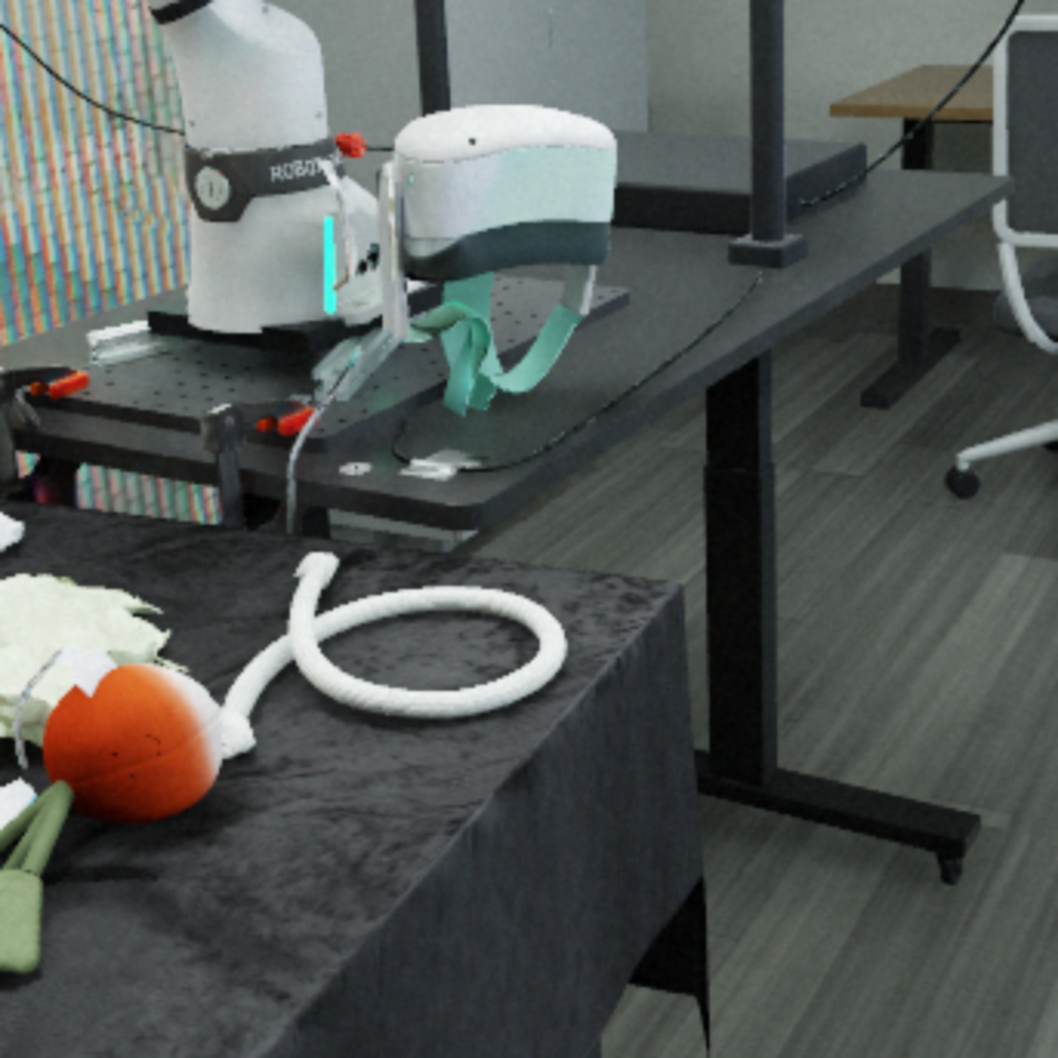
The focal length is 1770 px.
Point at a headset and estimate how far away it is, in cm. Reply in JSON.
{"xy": [458, 211], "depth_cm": 122.4}
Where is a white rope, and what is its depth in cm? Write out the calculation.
Pixel: (393, 704)
Endpoints: (256, 657), (542, 607)
Size in the image = √((542 − 256)² + (657 − 607)²) = 290 px
Real size ≈ 16.1 cm
Distance = focal length × real size ÷ size in the image = 1770 × 16.1 ÷ 290 = 98.3 cm
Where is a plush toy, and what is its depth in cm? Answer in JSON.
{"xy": [124, 723], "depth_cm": 78.1}
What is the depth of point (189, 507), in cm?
311.4
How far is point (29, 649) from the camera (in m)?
0.995
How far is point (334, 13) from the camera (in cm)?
316.3
